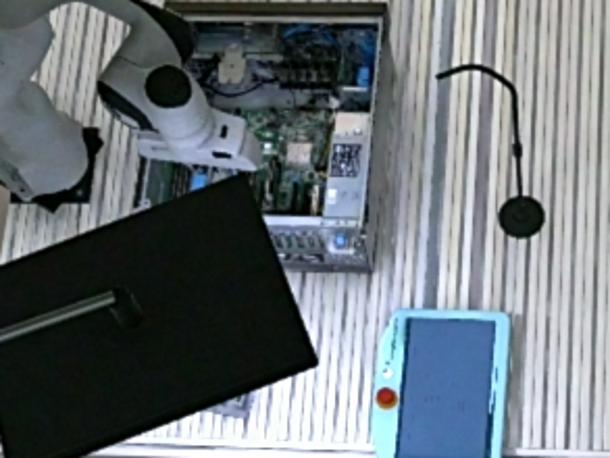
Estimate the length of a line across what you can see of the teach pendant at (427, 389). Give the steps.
True size ≈ 23.0 cm
Edges: (373, 385), (505, 395)
Apparent size = sqrt((505 - 373)^2 + (395 - 385)^2) = 132 px
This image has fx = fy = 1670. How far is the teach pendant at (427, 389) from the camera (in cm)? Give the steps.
Depth = focal length * true size / apparent size = 1670 * 23.0 / 132 = 291.0 cm
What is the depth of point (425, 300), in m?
2.992
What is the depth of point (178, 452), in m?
2.961
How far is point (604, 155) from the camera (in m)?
3.038
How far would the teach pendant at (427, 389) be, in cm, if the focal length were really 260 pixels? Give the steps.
Depth = focal length * true size / apparent size = 260 * 23.0 / 132 = 45.3 cm
